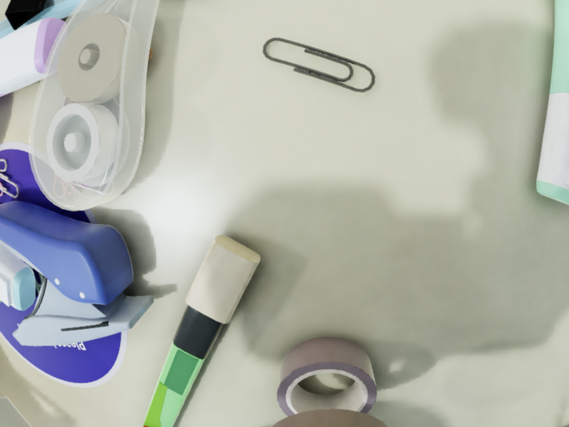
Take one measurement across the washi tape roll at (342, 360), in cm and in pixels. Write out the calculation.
Real size ≈ 3.3 cm
Edges: (278, 377), (373, 374)
Size in pixels = sqrt((373 - 278)^2 + (377 - 374)^2) = 95 px
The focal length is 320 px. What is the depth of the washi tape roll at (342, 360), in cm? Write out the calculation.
Distance from the camera = focal length * real size / size in pixels = 320 * 3.3 / 95 = 11.1 cm
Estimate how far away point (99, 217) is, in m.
0.099
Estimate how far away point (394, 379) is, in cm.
12.3
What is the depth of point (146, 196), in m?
0.097
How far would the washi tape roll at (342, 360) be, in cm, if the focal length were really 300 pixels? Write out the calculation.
Distance from the camera = focal length * real size / size in pixels = 300 * 3.3 / 95 = 10.4 cm
